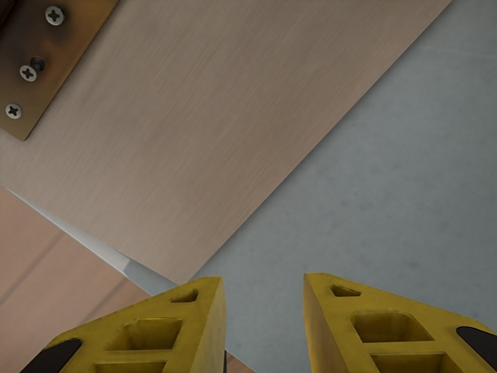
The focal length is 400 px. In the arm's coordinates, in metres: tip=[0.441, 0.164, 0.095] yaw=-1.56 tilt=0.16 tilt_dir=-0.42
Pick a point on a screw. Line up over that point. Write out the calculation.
Screw: pixel (51, 15)
Going straight down, the gripper lands at: (241, 145)
Gap right in the image ≈ -0.080 m
Gap up in the image ≈ 0.067 m
Image right, in the arm's axes = (cos(yaw), sin(yaw)) = (cos(-1.56), sin(-1.56)) = (0.011, -1.000)
Image up, in the arm's axes = (-sin(yaw), cos(yaw)) = (1.000, 0.011)
Move = gap right × image right + gap up × image up = -0.080 × (0.011, -1.000) + 0.067 × (1.000, 0.011) = (0.066, 0.081) m
Goal = tip + move = (0.441, 0.164) + (0.066, 0.081) = (0.507, 0.245) m
Distance to move = √(0.066² + 0.081²) = 0.104 m
Already lined up (within 0.02 m)? 0.104 ≥ 0.02, so no
